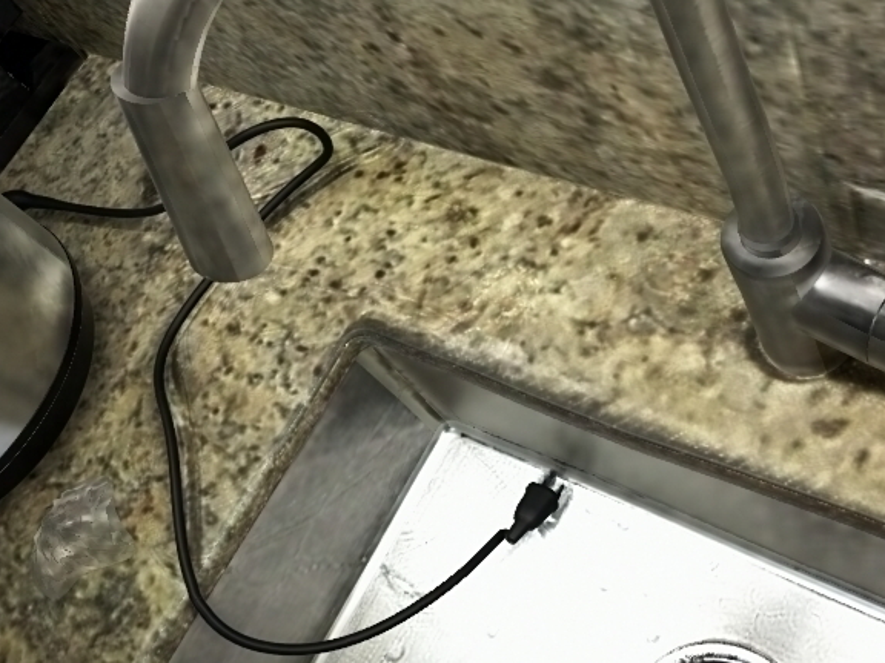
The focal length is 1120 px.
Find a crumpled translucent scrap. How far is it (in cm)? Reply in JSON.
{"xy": [69, 528], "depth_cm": 66.4}
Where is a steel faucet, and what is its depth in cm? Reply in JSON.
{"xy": [839, 296], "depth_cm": 49.1}
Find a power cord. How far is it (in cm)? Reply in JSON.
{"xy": [541, 502], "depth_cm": 72.8}
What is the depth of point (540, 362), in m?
0.625
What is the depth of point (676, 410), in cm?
58.0
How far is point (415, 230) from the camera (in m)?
0.705
